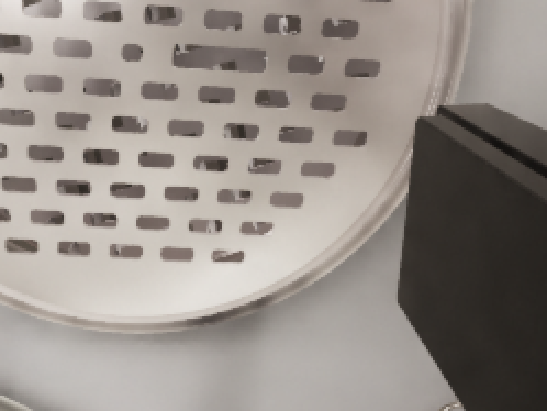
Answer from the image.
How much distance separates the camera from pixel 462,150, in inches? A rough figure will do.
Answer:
3 in
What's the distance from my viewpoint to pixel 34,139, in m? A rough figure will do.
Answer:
0.13 m
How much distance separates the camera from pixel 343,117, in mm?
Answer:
139 mm
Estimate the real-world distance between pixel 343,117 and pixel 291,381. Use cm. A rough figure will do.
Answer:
9 cm
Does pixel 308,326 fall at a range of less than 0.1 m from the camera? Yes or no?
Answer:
no
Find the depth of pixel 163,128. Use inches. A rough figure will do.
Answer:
5 in
